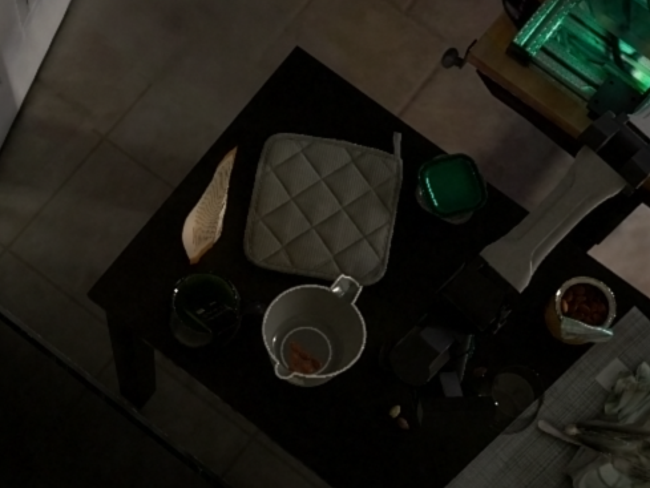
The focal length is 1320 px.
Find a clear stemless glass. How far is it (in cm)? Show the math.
Location: (511, 390)
Edges: (503, 368), (522, 430)
Apparent span = √((522 - 503)² + (430 - 368)²) = 65 px
Real span ≈ 9.3 cm
Distance = focal length × real span / apparent span = 1320 × 9.3 / 65 = 188.9 cm
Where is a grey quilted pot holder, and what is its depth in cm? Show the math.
Location: (307, 229)
Edges: (253, 187), (395, 212)
Apparent span = √((395 - 253)² + (212 - 187)²) = 144 px
Real span ≈ 20.9 cm
Distance = focal length × real span / apparent span = 1320 × 20.9 / 144 = 191.6 cm
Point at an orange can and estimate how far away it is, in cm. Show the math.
Location: (572, 333)
Edges: (543, 311), (615, 311)
Apparent span = 615 - 543 = 72 px
Real span ≈ 9.9 cm
Distance = focal length × real span / apparent span = 1320 × 9.9 / 72 = 181.5 cm
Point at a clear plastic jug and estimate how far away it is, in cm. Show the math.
Location: (338, 326)
Edges: (304, 284), (329, 378)
Apparent span = √((329 - 304)² + (378 - 284)²) = 97 px
Real span ≈ 13.1 cm
Distance = focal length × real span / apparent span = 1320 × 13.1 / 97 = 178.3 cm
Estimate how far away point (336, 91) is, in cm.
198.5
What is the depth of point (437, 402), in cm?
159.7
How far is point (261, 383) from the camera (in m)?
1.839
